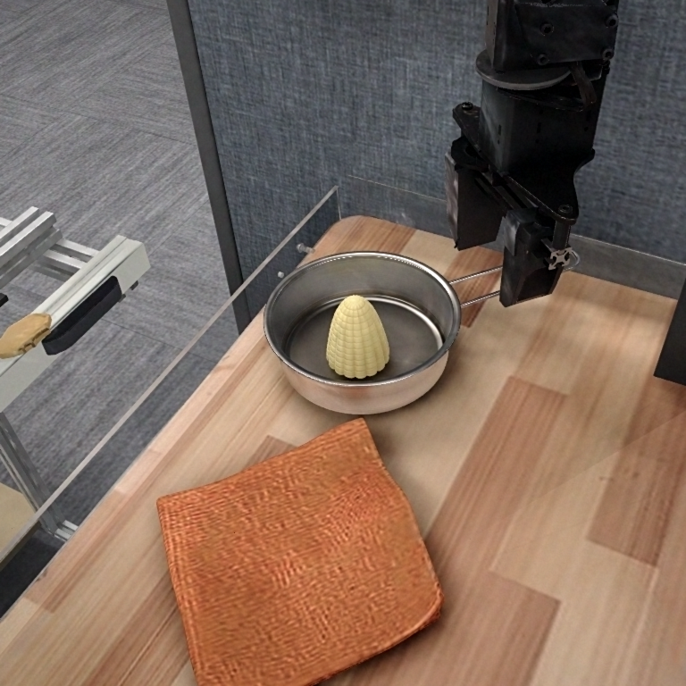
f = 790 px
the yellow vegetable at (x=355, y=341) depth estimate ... 0.379 metres
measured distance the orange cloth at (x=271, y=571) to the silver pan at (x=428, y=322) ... 0.162 metres
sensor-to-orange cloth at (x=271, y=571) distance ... 0.315 metres
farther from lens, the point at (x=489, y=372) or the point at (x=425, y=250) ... the point at (x=425, y=250)
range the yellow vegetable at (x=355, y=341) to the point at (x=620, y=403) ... 0.128 metres
